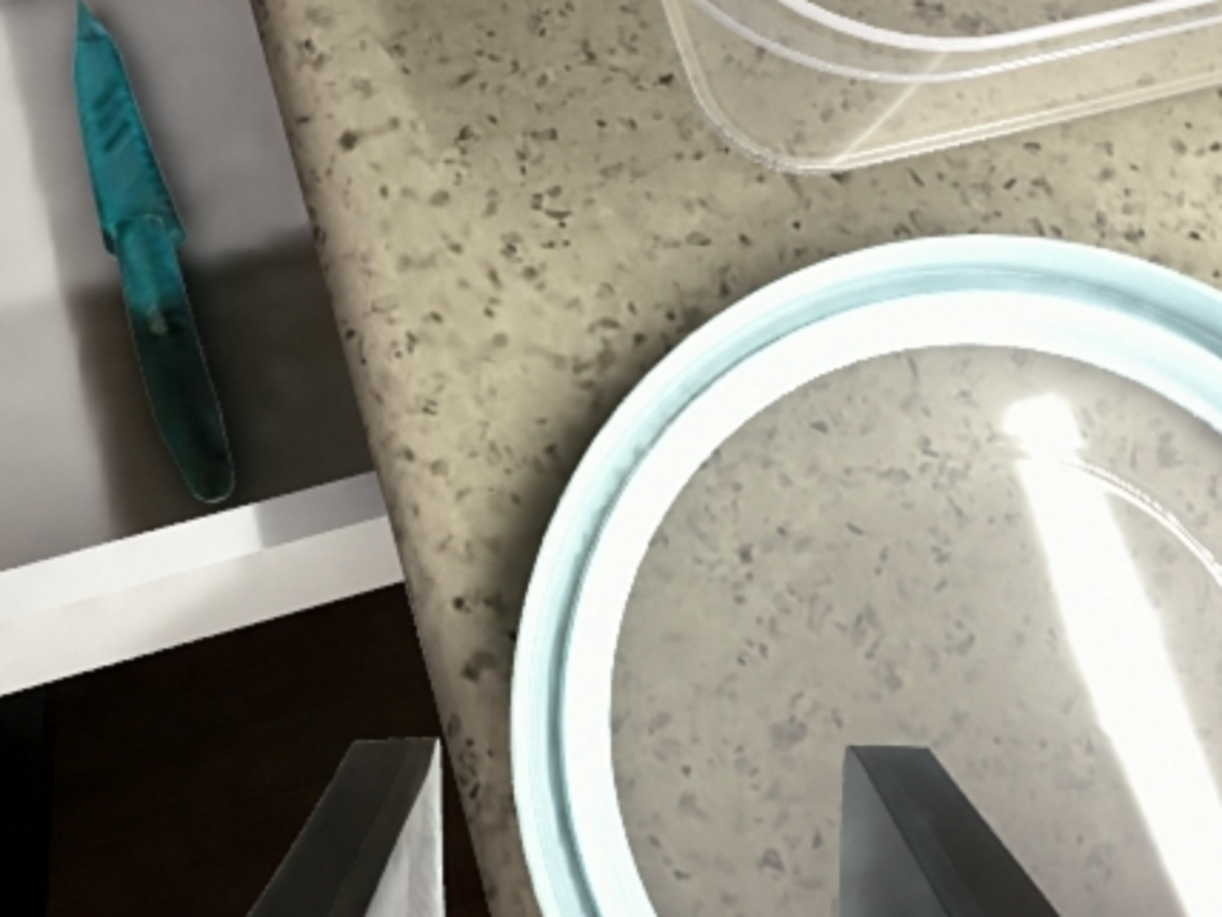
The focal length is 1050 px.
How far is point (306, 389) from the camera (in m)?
0.349
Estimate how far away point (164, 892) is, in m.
0.990
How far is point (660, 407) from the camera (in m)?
0.210
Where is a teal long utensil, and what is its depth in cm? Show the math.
Location: (178, 395)
Edge pixels: (130, 217), (212, 502)
Size in pixels = √((212 − 130)² + (502 − 217)²) = 297 px
True size ≈ 10.0 cm
Depth = focal length × true size / size in pixels = 1050 × 10.0 / 297 = 35.4 cm
